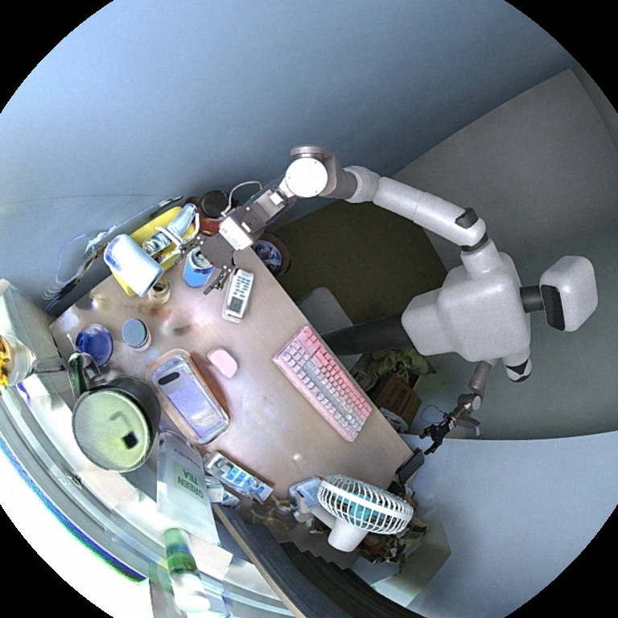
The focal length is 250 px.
lens-to-pixel (x=208, y=232) distance: 22.2 in
real distance the white remote control located at (x=240, y=278) to the green bottle located at (x=176, y=549): 23.7 in
sensor-to-pink keyboard located at (x=316, y=362) distance: 26.6 in
camera-nearest of the white remote control located at (x=240, y=278) and the green bottle located at (x=176, y=549): the green bottle
pixel (x=331, y=582) z-depth: 14.8 in
